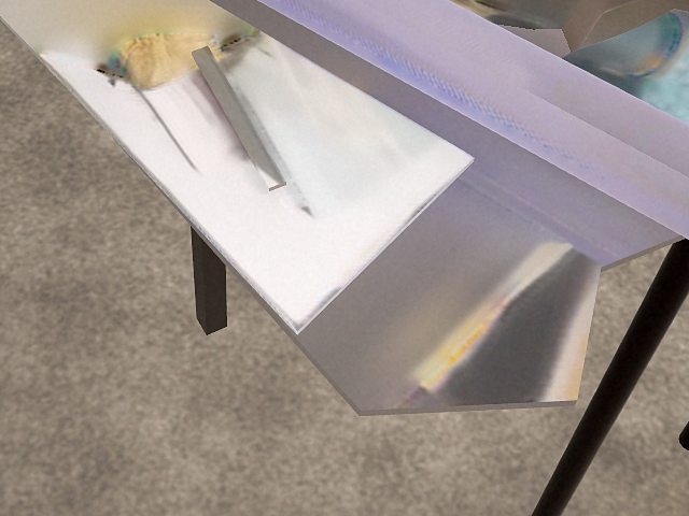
* **estimated depth of the grey strip near (226, 90):** 103.6 centimeters
* **point (422, 31) distance from the grey strip near (226, 90):** 18.5 centimeters
* **point (606, 99) camera depth:** 93.9 centimeters
* **viewer distance to point (578, 146):** 94.2 centimeters
* **measured depth of point (422, 31):** 98.9 centimeters
* **d(point (606, 99), point (314, 1)):** 27.7 centimeters
